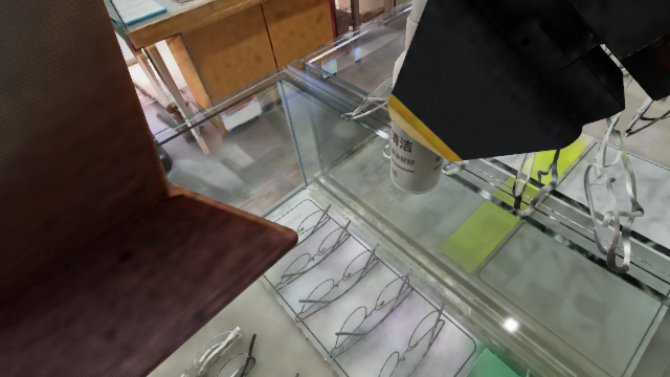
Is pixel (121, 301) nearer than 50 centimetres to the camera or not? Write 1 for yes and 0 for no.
1
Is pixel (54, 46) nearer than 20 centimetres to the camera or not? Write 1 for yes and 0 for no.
1
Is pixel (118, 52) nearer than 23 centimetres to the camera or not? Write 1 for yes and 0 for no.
1
